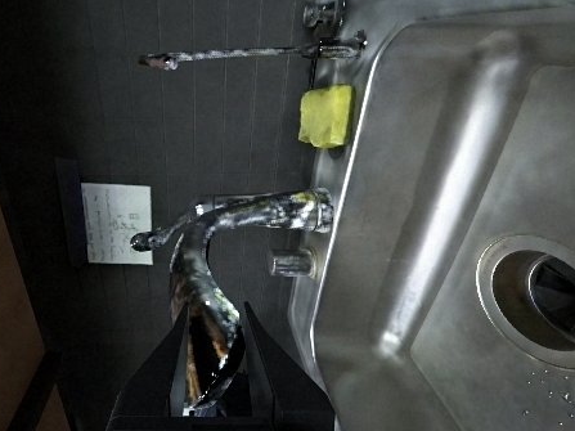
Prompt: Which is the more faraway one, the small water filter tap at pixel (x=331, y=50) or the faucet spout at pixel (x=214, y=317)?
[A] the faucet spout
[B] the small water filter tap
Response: [B] the small water filter tap

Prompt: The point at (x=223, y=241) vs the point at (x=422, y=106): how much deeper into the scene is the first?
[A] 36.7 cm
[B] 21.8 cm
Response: [B] 21.8 cm

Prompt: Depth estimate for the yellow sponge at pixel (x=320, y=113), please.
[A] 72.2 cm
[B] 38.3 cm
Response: [B] 38.3 cm

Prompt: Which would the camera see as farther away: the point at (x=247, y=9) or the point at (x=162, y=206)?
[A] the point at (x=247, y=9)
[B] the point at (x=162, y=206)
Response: [B] the point at (x=162, y=206)

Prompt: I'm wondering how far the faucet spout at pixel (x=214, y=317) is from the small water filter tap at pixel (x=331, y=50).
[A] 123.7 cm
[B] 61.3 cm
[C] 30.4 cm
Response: [C] 30.4 cm

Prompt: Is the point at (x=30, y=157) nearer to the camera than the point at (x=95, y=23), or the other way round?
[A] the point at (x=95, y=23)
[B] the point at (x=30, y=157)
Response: [A] the point at (x=95, y=23)

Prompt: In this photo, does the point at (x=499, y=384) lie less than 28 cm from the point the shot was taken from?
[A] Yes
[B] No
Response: [B] No

